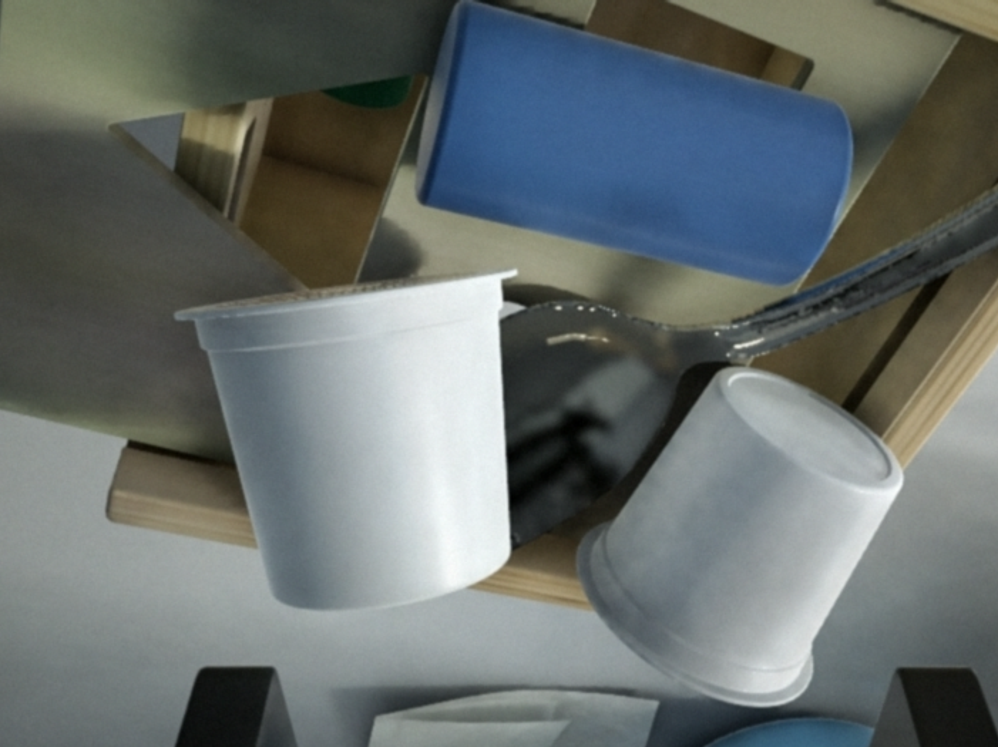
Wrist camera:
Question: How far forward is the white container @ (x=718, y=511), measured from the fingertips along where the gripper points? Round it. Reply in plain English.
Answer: 6 cm.

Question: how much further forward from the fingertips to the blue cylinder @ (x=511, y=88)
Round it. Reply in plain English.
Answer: Estimated 7 cm.

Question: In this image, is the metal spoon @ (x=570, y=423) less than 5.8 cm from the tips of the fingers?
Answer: no

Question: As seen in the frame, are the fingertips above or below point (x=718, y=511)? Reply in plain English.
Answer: In the frame, the fingertips are below point (x=718, y=511).

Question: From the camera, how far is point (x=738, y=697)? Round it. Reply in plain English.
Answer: That's 19 cm.

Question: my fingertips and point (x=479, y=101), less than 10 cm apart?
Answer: yes

